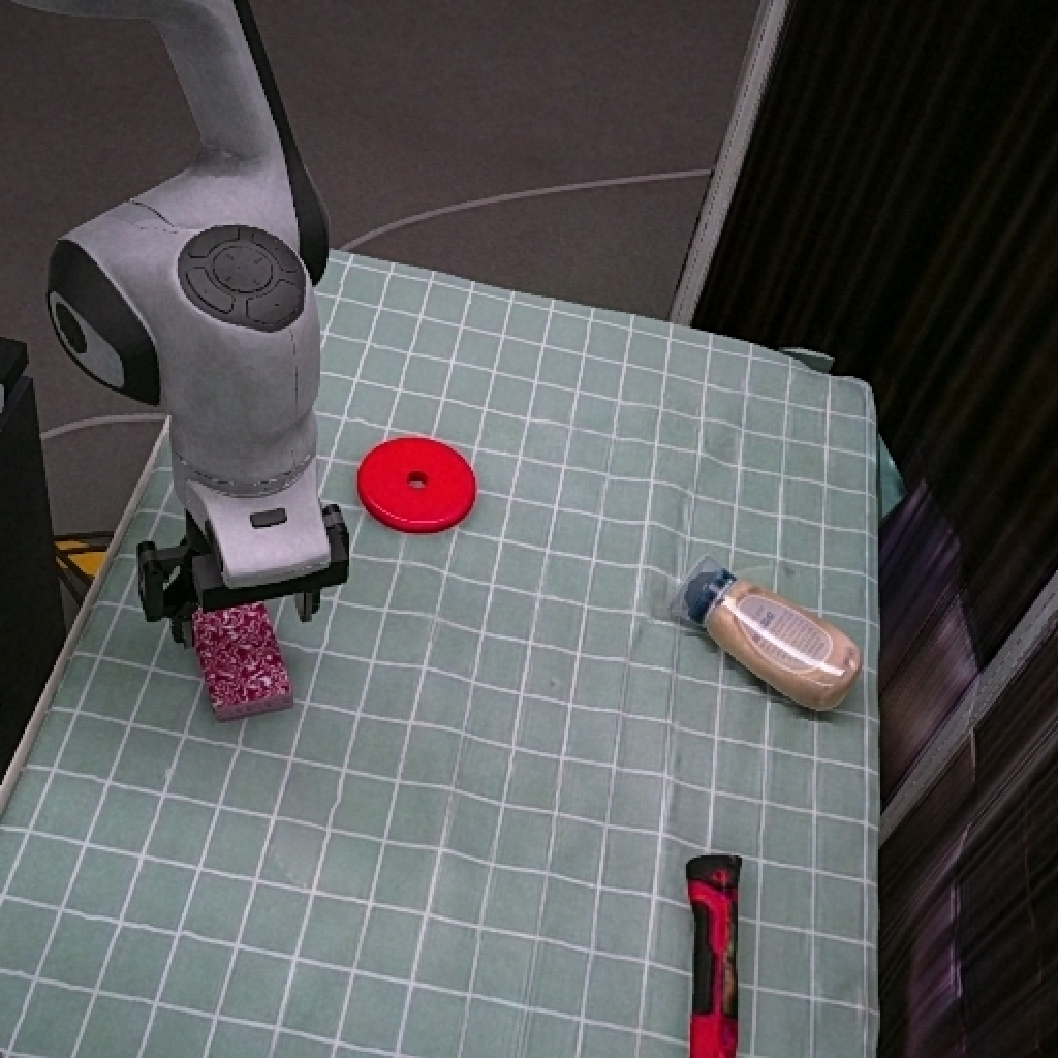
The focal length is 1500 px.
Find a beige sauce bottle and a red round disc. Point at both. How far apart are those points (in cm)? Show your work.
Beige sauce bottle: pixel (806, 666), depth ≈ 114.1 cm
Red round disc: pixel (428, 505), depth ≈ 121.5 cm
Gap in the image plane ≈ 31.8 cm
Depth gap = 121.5 - 114.1 = 7.4 cm
Distance = √(gap in the image plane² + depth gap²) = √(31.8² + 7.4²) = 32.6 cm
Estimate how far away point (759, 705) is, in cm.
116.4
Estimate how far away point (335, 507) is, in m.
1.015
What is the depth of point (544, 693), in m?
1.138
